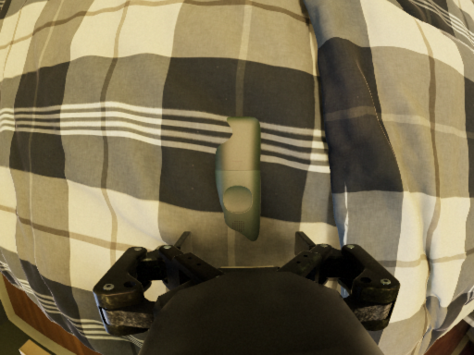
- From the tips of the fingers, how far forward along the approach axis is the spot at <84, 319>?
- Approx. 3.0 centimetres.
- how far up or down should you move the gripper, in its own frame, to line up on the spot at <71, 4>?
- Move 31.7 centimetres up.
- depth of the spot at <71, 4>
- Around 19.0 centimetres.
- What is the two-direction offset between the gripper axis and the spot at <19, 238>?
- Go 36.3 centimetres left and 4.8 centimetres down.
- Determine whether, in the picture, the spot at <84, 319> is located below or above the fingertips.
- In the picture, the spot at <84, 319> is below the fingertips.
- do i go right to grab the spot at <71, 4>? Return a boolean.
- false
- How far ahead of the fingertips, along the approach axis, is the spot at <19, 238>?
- About 3.4 centimetres.
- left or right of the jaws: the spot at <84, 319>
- I'm going with left.
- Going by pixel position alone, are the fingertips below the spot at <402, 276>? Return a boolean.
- False.
